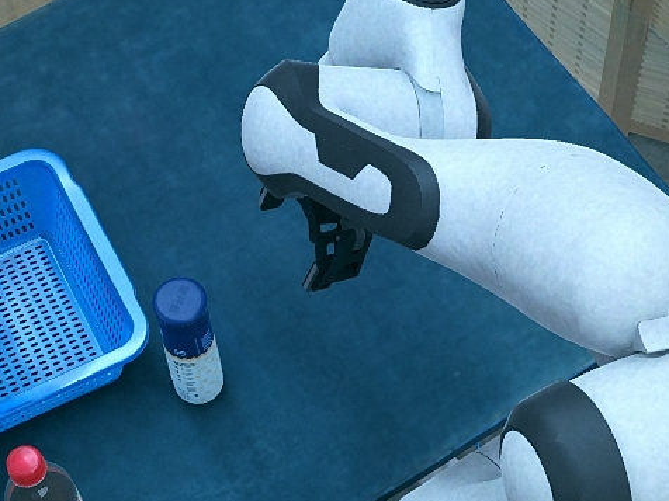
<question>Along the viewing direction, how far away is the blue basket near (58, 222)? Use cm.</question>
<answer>The estimated depth of the blue basket near (58, 222) from the camera is 180.0 centimetres.</answer>
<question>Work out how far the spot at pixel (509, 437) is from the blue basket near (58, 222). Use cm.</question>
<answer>In the real scene, the spot at pixel (509, 437) and the blue basket near (58, 222) are separated by 92.6 centimetres, point to point.</answer>
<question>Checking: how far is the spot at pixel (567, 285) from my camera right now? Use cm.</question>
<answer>The z-distance from the camera to the spot at pixel (567, 285) is 98.6 centimetres.</answer>
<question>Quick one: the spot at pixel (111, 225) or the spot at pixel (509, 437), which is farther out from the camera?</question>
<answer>Of the two, the spot at pixel (509, 437) and the spot at pixel (111, 225), the farther is the spot at pixel (111, 225).</answer>
